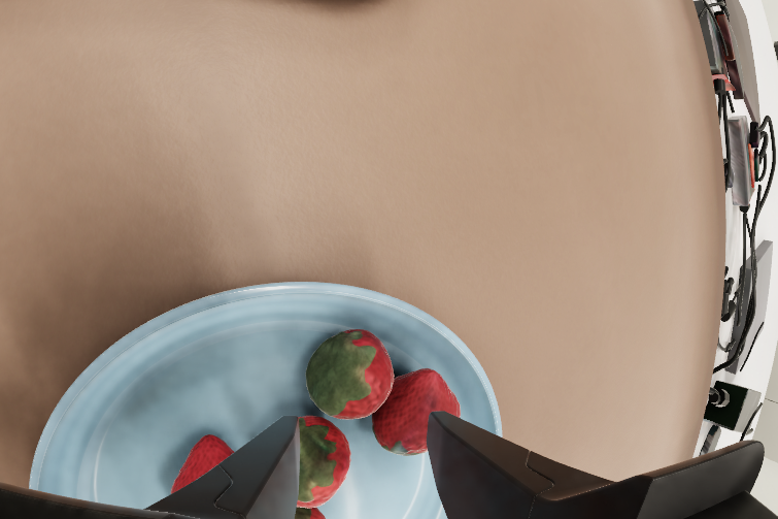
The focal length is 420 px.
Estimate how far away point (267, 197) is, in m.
0.143
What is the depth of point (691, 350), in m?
0.331
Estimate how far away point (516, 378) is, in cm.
21.4
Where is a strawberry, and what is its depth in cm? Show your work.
Position in the image: (358, 356)
Opposite edges: (310, 396), (389, 356)
Size in pixels = √((389 - 310)² + (396 - 356)²) = 89 px
Physical size ≈ 3.0 cm
Depth = focal length · physical size / size in pixels = 420 · 3.0 / 89 = 14.2 cm
